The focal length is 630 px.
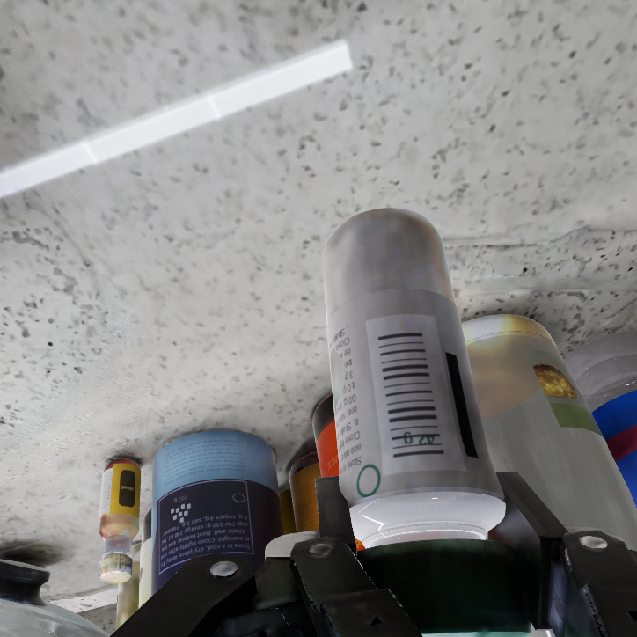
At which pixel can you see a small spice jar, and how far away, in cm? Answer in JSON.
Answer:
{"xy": [386, 386], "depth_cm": 15.2}

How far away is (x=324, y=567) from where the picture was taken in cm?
11.1

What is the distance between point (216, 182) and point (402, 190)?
0.081 meters

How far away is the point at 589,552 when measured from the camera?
0.379ft

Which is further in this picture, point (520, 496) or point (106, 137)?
point (106, 137)

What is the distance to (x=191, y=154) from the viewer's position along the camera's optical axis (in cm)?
25.6

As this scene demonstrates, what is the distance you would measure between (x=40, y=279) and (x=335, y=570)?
23.1cm

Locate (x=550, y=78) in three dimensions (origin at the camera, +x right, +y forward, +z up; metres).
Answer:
(0.090, 0.258, 0.093)

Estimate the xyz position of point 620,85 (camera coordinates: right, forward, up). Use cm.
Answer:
(12.0, 26.5, 9.2)

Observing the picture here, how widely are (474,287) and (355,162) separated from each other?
10.6 cm

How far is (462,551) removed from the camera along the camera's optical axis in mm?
130

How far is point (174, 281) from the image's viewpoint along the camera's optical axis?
0.993 feet

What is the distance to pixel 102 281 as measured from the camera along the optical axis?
0.296m

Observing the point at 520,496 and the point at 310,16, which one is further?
the point at 310,16

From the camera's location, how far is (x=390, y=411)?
5.85 inches

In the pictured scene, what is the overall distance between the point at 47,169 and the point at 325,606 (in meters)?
0.217

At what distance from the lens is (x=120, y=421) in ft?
1.237

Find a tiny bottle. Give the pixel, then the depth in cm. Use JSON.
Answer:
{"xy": [119, 472], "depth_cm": 39.3}

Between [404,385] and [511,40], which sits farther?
[511,40]
